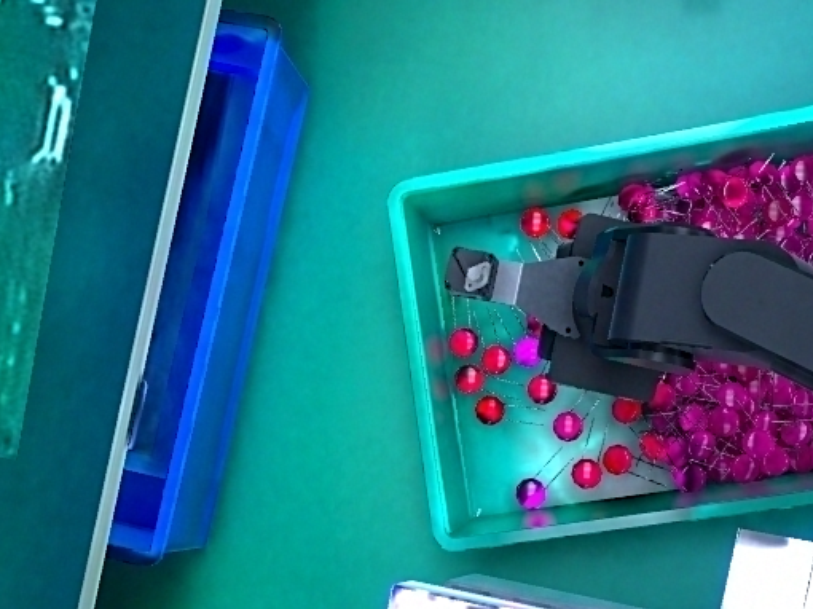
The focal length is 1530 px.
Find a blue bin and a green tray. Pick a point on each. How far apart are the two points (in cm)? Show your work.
Blue bin: at (196, 471), depth ≈ 98.7 cm
Green tray: at (464, 504), depth ≈ 100.0 cm
Difference in the image plane ≈ 17.5 cm
Depth difference = 100.0 − 98.7 = 1.3 cm
Straight-line distance = √(difference in the image plane² + depth difference²) = √(17.5² + 1.3²) = 17.5 cm
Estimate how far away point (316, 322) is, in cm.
104.9
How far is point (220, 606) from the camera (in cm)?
104.5
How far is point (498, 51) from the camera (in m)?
1.04
